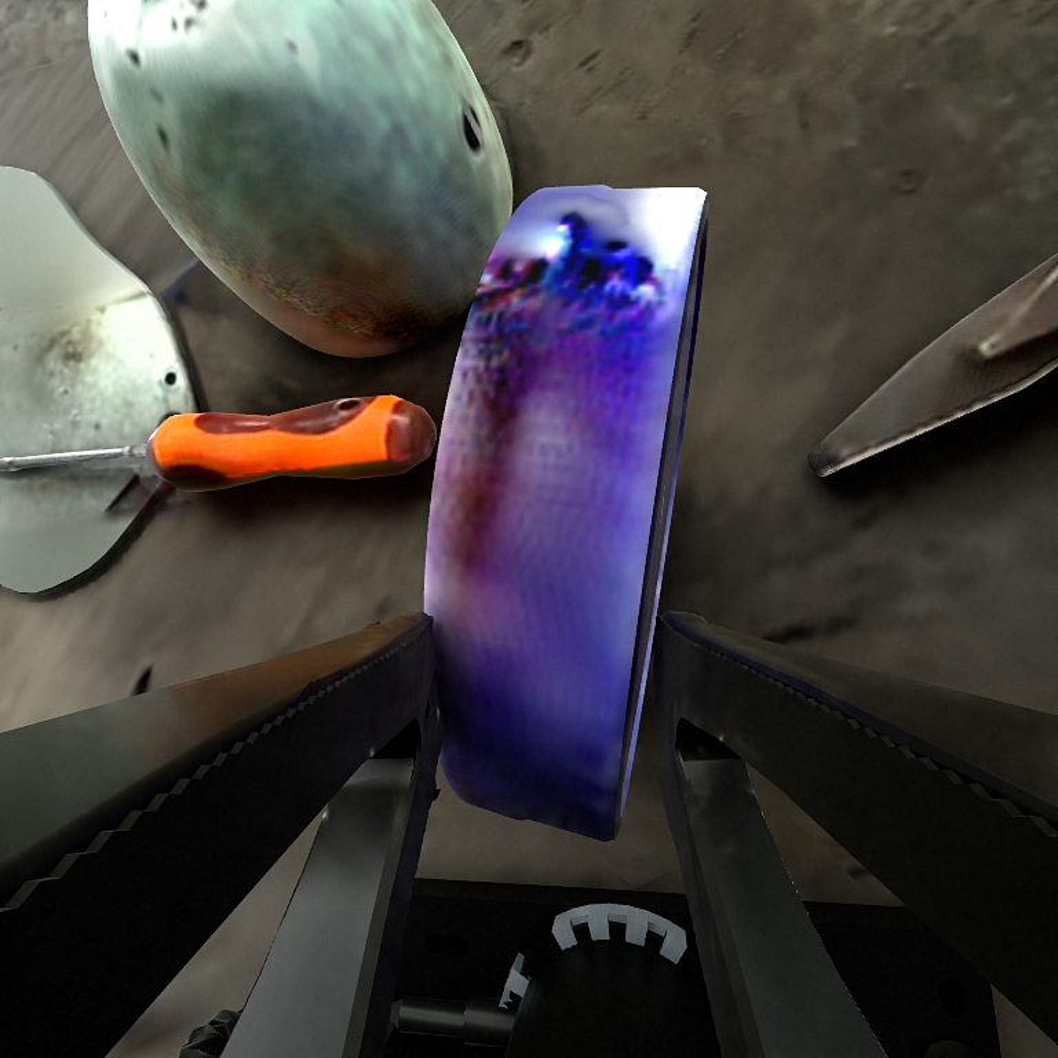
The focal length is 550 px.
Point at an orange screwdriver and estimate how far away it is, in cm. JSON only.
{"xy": [318, 449], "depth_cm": 18.9}
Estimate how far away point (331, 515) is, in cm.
21.6
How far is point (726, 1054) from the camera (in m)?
0.045
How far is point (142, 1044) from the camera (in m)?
0.215
